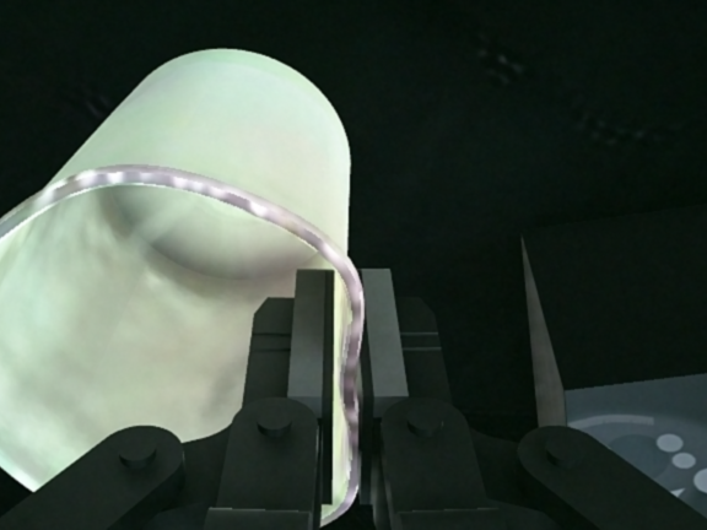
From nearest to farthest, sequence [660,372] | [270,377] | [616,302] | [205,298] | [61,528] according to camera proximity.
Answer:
[61,528], [270,377], [205,298], [660,372], [616,302]

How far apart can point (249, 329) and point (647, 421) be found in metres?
0.127

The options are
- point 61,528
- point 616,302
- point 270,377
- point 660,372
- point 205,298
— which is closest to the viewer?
point 61,528

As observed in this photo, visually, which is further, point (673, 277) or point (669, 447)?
point (673, 277)

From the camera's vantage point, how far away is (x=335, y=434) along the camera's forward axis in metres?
0.177

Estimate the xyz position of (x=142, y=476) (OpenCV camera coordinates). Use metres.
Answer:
(-0.027, 0.027, 0.126)

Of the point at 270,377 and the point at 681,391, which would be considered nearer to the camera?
the point at 270,377

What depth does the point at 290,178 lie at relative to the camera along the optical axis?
0.506 ft

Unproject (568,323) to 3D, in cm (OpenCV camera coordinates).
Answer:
(6.5, 1.8, 29.8)

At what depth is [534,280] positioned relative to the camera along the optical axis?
320 millimetres

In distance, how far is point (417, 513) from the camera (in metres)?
0.116

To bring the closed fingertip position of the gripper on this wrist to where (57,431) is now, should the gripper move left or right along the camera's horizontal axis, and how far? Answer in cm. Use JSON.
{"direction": "left", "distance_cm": 5.2}

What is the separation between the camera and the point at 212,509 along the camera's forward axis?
0.381 ft

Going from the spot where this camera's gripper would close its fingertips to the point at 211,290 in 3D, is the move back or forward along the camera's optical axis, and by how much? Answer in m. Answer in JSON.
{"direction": "forward", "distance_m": 0.054}

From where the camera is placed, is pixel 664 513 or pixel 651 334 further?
pixel 651 334

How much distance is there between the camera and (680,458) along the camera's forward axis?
287 millimetres

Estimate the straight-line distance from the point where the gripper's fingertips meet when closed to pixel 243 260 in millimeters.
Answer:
61

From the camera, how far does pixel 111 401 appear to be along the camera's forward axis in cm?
19.0

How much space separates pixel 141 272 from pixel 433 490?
0.372 feet

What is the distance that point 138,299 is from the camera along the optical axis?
8.40 inches

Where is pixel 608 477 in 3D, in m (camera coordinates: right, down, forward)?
(0.033, 0.028, 0.128)

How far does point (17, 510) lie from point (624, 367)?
0.641ft

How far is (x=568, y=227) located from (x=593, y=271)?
0.094ft

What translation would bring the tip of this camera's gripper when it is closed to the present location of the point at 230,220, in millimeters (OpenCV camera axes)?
(-26, -22, 50)

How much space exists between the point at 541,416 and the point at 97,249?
0.696ft

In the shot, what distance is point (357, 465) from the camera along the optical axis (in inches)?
6.26
